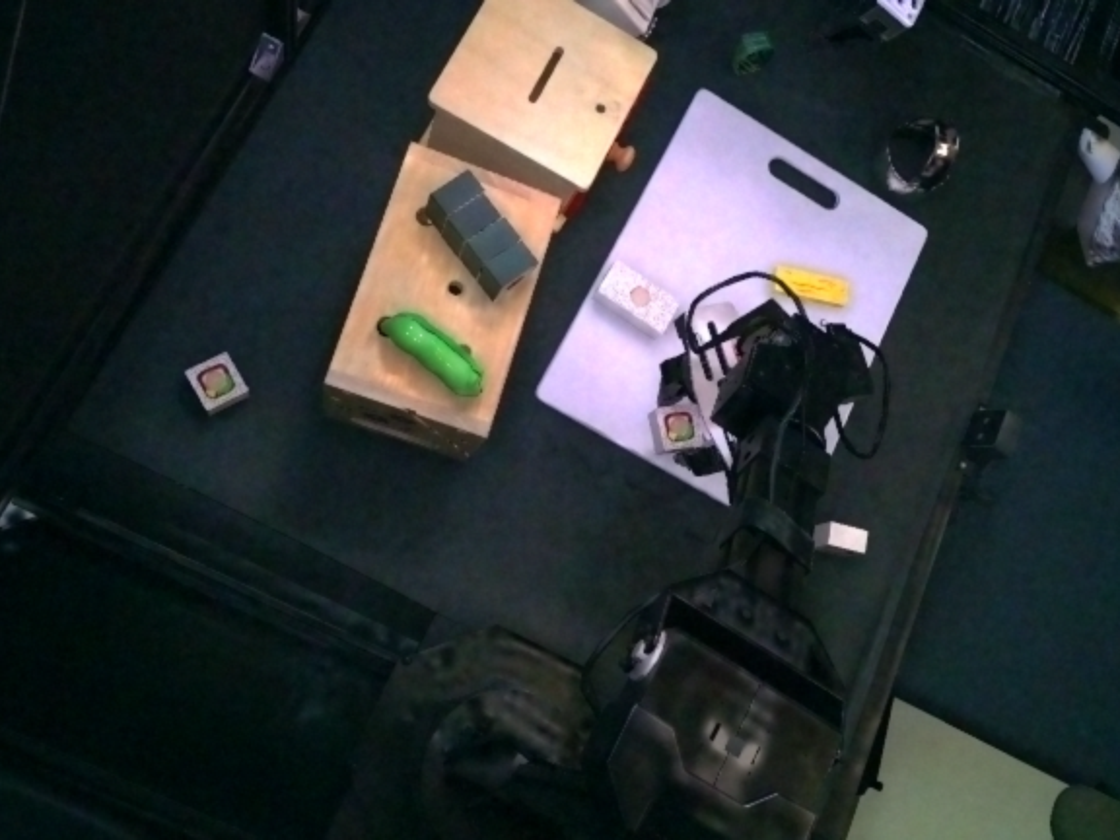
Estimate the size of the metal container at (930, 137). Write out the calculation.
Physical size ≈ 9.2 cm
Edges: (877, 185), (958, 129)
Apparent size = √((958 - 877)² + (185 - 129)²) = 98 px
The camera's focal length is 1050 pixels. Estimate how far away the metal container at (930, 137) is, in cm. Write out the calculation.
Distance from the camera = focal length × physical size / apparent size = 1050 × 9.2 / 98 = 98.6 cm
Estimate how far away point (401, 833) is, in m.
0.810
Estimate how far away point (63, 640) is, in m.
0.809
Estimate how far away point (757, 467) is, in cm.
57.2
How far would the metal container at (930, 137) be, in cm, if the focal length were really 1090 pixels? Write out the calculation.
Distance from the camera = focal length × physical size / apparent size = 1090 × 9.2 / 98 = 102.3 cm
